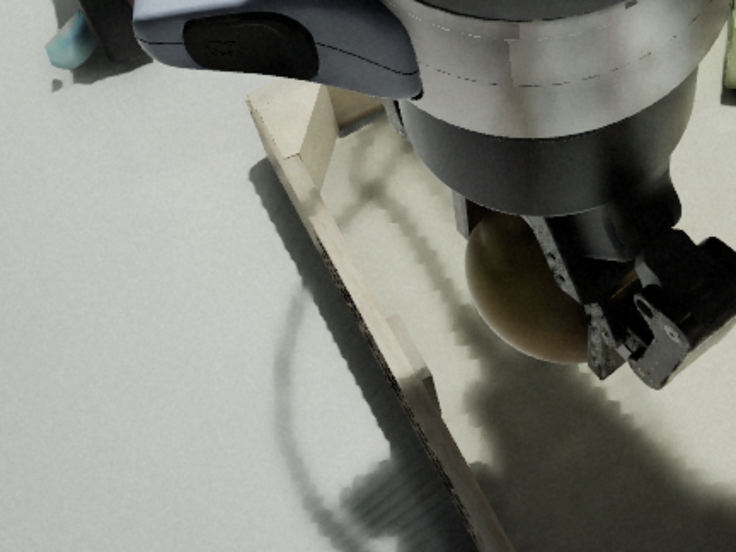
Q: What distance separates the surface at x=34, y=547 from the camera, in centimetres? A rough figure will do. Digits only.
A: 67
Q: Which of the surface at x=510, y=251 and the surface at x=23, y=24 is at the greater distance from the camera?
A: surface at x=23, y=24
Q: Could you work out the distance between the surface at x=702, y=116 and the surface at x=23, y=24, in centimetres? A rough figure will do. Digits only.
A: 33
Q: Need depth of the surface at x=540, y=522 from the camera. Use centimetres. A rough figure will do. Digits only.
A: 65
Q: Judging from the image, how far is the surface at x=540, y=522 from the surface at x=108, y=224, in centimetres? A rough figure will do. Digits only.
A: 24
Q: the surface at x=702, y=116 further than 170 centimetres from cam
(yes/no)
A: no
Q: Using depth, how far is the surface at x=510, y=251 from the surface at x=181, y=162, in centimetres? A rough figure will do. Digits only.
A: 29
